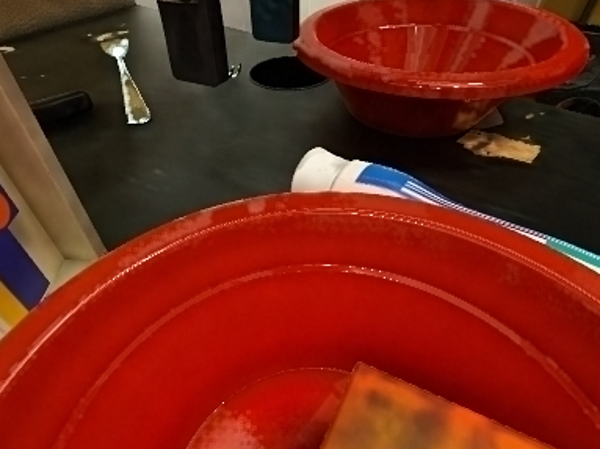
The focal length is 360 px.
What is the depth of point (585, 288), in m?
0.090
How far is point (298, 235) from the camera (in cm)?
11.8
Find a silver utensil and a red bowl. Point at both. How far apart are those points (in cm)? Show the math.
Silver utensil: at (133, 107), depth ≈ 27.5 cm
Red bowl: at (434, 77), depth ≈ 18.1 cm
Difference in the image plane ≈ 18.7 cm
Depth difference = 27.5 - 18.1 = 9.4 cm
Total distance = √(difference in the image plane² + depth difference²) = √(18.7² + 9.4²) = 20.9 cm
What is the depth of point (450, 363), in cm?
11.4
